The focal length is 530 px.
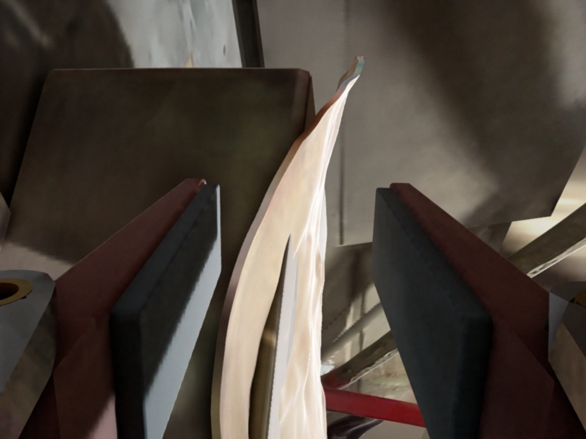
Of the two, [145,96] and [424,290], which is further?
[145,96]

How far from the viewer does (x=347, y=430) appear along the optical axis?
1.245 metres

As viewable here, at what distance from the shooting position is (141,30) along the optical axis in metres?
0.252

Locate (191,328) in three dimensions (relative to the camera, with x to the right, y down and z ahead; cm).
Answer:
(-1.5, 1.7, 8.1)

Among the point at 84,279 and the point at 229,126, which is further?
the point at 229,126

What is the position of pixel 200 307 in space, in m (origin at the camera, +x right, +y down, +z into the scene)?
(-0.015, 0.015, 0.088)

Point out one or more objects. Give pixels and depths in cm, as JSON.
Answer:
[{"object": "dark red bar", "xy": [359, 401], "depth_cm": 86.5}]

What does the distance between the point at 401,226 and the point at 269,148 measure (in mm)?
79

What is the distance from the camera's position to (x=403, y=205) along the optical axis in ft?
0.311

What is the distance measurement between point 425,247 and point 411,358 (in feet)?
0.052

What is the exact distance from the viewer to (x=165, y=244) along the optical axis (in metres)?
0.072

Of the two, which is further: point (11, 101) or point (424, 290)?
point (11, 101)

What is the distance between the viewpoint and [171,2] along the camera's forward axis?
0.938ft

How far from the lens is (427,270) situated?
6.7 cm

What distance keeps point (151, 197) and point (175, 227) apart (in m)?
0.079

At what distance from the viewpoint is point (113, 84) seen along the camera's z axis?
0.168 m

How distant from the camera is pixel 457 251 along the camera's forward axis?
69 millimetres

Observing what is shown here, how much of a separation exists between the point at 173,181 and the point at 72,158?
3.4 centimetres
